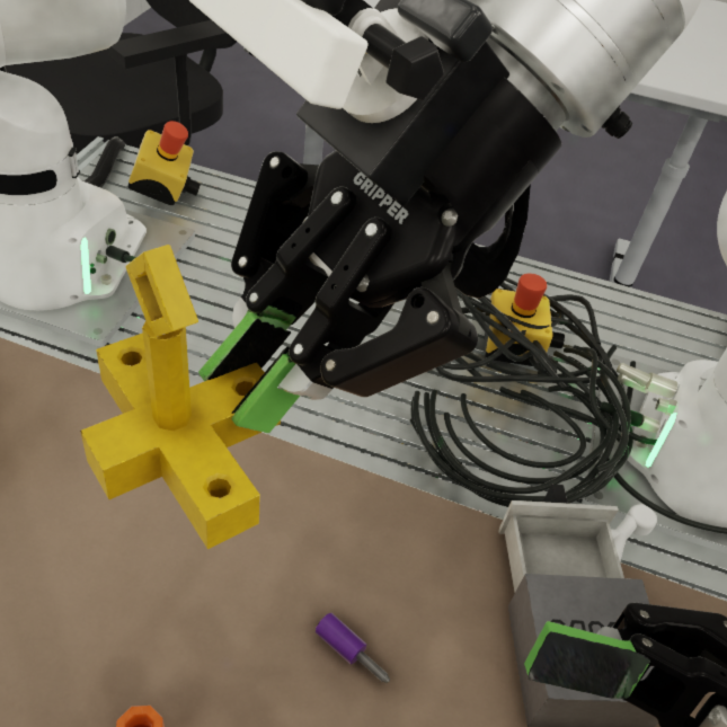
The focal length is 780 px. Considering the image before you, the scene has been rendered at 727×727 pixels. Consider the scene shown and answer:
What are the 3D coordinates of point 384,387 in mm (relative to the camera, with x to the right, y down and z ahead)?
(9, 10, 324)

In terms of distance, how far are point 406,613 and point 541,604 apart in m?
0.097

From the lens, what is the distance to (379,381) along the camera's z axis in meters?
0.316

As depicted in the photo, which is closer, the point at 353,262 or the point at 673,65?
the point at 353,262

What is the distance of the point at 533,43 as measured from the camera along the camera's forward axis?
0.271 m

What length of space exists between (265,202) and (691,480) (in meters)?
0.627

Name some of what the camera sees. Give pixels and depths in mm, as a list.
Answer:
- yellow cross-shaped block (194, 471): 313 mm
- emergency stop button (162, 152): 1090 mm
- purple cylinder (339, 641): 526 mm

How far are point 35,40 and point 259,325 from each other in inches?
22.18

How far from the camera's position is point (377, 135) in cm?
27.6

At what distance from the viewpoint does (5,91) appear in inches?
30.91

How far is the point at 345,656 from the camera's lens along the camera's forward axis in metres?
0.525

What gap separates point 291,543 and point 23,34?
541 mm

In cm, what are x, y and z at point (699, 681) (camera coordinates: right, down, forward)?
(13.4, 12.7, 31.5)

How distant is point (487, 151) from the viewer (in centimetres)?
29.0

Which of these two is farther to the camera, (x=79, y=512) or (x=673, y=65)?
(x=673, y=65)

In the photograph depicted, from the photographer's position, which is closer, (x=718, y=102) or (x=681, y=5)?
(x=681, y=5)

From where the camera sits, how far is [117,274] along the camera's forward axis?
0.987 m

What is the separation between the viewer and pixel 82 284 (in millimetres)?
943
